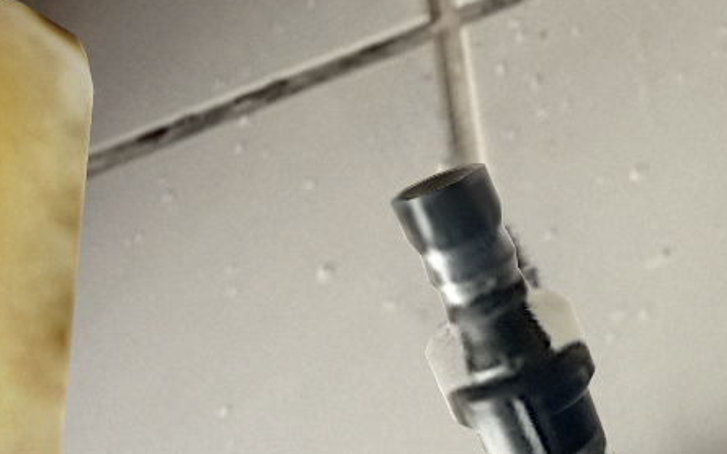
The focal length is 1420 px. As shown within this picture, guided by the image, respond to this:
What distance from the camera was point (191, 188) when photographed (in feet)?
1.256

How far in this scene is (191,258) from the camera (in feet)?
1.209

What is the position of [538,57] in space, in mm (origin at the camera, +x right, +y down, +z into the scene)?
(44, -42, 353)

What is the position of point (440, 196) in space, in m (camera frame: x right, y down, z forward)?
(0.011, -0.004, 0.204)

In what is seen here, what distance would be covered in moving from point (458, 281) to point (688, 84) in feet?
0.461

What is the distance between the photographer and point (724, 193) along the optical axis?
12.11 inches

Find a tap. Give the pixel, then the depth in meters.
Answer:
[538,436], 0.211 meters

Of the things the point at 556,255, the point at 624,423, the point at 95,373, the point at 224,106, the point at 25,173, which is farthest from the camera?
the point at 224,106

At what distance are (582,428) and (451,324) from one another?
0.025 metres

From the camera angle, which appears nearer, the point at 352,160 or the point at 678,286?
the point at 678,286

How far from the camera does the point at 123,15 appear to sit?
1.435 feet

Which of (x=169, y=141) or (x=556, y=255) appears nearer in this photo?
(x=556, y=255)

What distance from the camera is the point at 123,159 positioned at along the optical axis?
1.317ft

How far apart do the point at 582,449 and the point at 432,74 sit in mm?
170

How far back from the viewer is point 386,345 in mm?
326

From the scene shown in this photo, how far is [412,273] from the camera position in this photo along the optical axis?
0.334 meters

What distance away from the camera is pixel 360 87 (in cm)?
37.5

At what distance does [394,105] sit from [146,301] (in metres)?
0.082
